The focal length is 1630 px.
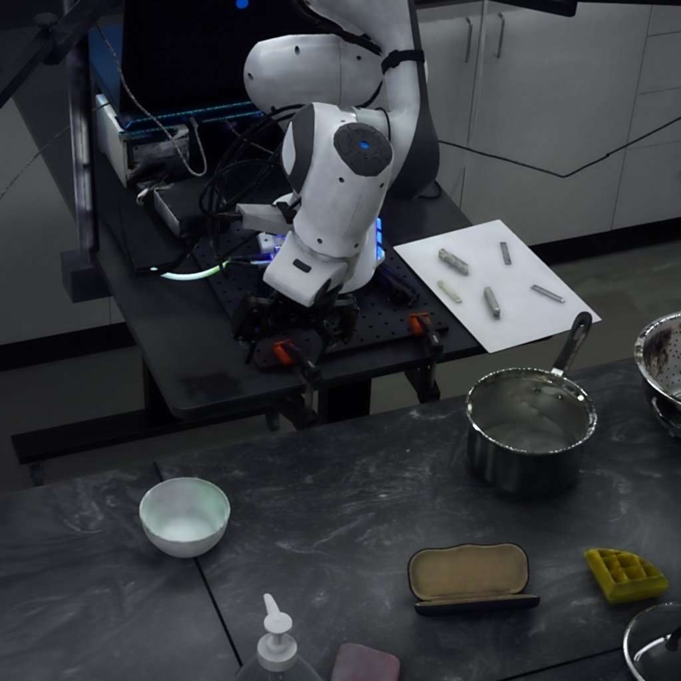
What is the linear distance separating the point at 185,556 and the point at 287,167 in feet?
1.761

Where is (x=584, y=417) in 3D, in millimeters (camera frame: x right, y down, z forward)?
(334, 106, 2225)

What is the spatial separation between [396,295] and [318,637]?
66.7cm

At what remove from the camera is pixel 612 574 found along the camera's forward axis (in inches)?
80.78

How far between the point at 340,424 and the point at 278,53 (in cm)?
52.3

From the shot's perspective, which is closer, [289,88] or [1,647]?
[1,647]

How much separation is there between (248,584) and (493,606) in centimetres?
31.0

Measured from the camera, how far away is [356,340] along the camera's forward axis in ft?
7.890

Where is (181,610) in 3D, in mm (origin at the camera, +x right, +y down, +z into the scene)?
(-196, 333, 2012)

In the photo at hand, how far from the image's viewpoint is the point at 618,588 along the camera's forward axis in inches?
80.06

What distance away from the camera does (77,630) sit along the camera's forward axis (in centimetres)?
197.8

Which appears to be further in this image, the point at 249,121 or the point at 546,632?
the point at 249,121

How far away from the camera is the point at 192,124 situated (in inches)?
105.32

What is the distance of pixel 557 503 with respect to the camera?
219.8cm

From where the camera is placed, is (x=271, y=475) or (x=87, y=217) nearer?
(x=271, y=475)

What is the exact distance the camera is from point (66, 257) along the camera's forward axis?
2.585 metres

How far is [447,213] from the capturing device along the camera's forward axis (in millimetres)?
2702
